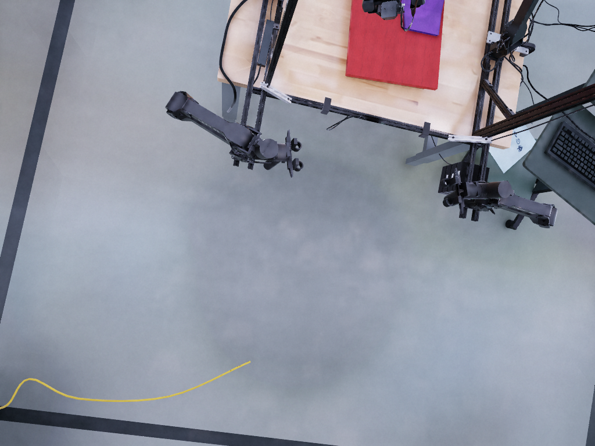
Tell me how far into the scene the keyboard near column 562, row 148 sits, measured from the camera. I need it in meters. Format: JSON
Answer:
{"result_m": 1.64}
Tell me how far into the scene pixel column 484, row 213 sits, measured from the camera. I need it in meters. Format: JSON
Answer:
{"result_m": 2.58}
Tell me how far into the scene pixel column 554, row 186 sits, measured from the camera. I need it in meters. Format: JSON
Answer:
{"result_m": 1.66}
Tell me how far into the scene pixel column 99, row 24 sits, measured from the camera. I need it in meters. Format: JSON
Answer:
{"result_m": 2.19}
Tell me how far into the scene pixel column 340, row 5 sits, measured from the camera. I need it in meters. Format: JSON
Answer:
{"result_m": 1.56}
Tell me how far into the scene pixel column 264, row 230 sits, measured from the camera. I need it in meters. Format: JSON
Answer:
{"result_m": 2.33}
